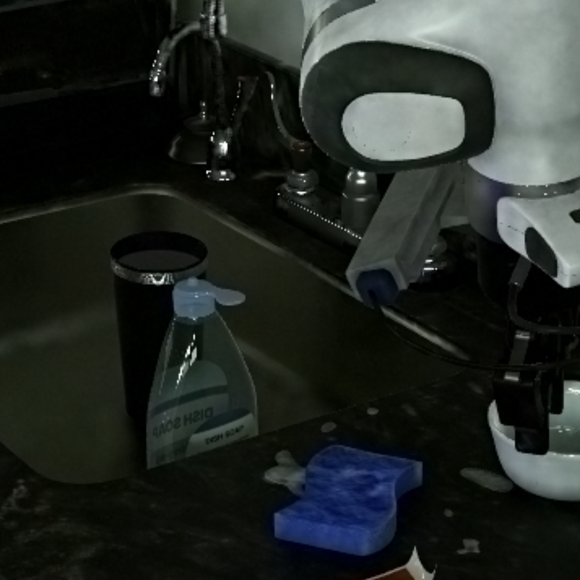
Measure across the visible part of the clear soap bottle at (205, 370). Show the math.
True span ≈ 7.5 cm
Opposite edges: (154, 373), (248, 369)
Span in pixels = √((248 − 154)² + (373 − 369)²) = 94 px
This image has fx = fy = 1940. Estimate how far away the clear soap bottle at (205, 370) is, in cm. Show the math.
Depth = focal length × true span / span in pixels = 1940 × 7.5 / 94 = 154.8 cm
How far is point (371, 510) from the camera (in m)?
1.323
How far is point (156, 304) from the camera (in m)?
1.724
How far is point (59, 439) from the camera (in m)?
1.771
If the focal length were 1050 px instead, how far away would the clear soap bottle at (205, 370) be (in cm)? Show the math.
Depth = focal length × true span / span in pixels = 1050 × 7.5 / 94 = 83.8 cm
